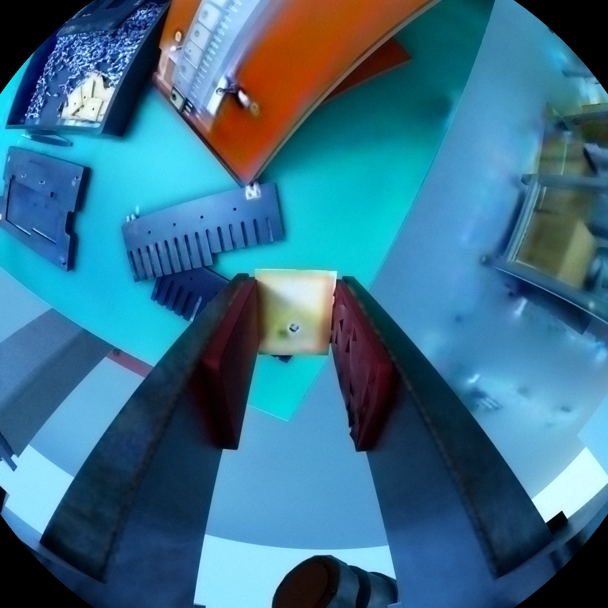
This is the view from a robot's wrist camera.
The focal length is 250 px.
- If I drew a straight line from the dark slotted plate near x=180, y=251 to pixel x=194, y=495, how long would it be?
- Straight line: 21.5 cm.
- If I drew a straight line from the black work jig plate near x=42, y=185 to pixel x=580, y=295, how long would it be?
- Straight line: 126.8 cm.
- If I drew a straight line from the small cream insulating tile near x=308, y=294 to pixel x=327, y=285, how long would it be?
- Straight line: 0.6 cm.
